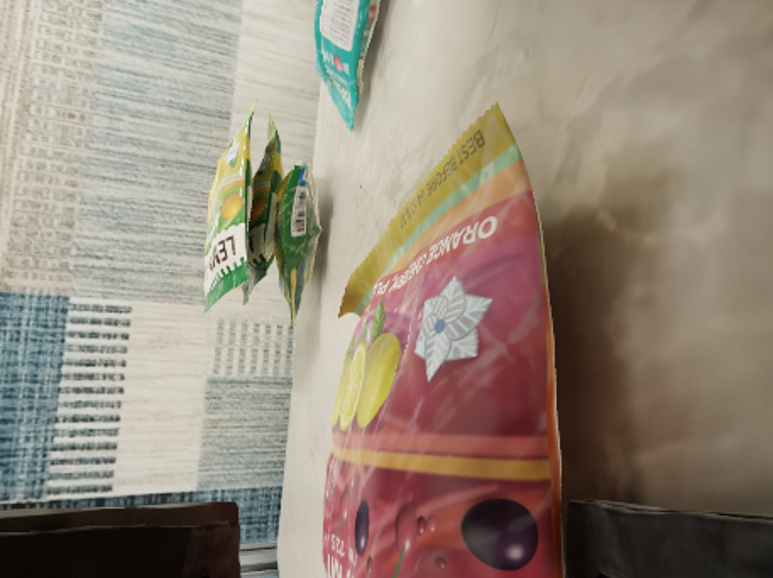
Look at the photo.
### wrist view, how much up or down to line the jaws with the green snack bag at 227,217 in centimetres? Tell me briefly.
10.7cm up in the tool frame.

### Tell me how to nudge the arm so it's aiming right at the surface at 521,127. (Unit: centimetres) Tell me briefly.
Roughly 3.0cm to the right and 8.8cm up.

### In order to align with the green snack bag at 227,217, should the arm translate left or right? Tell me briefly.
The answer is left.

